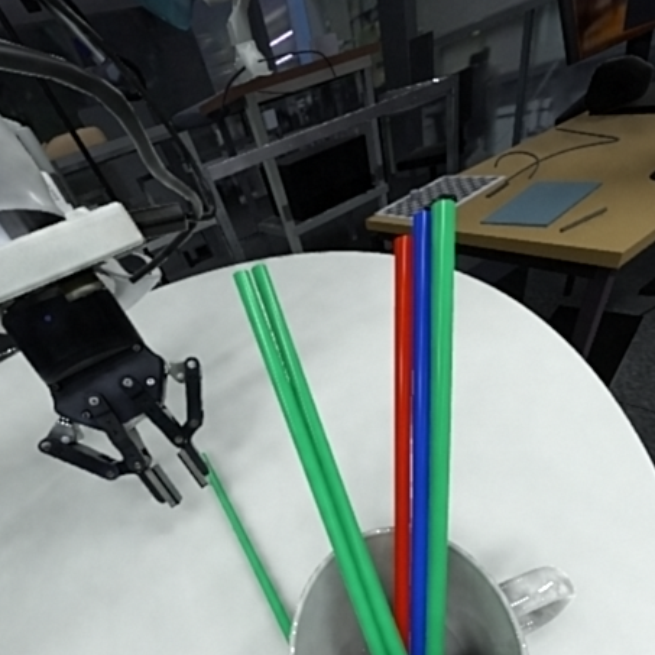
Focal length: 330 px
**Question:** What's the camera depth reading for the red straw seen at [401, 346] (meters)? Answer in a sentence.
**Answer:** In camera coordinates, the red straw seen at [401, 346] has a depth of 0.141 meters.

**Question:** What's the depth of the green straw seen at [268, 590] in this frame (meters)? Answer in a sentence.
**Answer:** The estimated depth of the green straw seen at [268, 590] from the camera is 0.196 meters.

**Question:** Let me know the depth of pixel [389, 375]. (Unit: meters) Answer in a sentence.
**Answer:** From the look of it, pixel [389, 375] is 0.387 meters from the camera.

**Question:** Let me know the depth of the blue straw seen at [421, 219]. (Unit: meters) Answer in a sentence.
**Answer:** The range from the camera to the blue straw seen at [421, 219] is 0.144 meters.

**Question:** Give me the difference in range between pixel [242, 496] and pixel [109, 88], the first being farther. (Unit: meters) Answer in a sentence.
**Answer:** With pixel [109, 88] set to zero depth, pixel [242, 496] sits at 0.173 meters.

